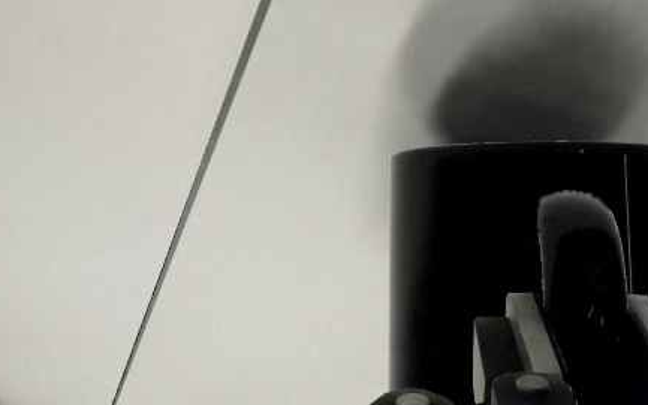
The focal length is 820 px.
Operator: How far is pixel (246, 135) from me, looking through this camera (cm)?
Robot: Around 26.7cm.
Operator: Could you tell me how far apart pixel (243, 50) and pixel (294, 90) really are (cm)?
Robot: Around 2.0cm.
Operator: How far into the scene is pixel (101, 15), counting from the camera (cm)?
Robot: Around 23.6cm.
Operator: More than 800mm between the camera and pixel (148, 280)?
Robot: No.
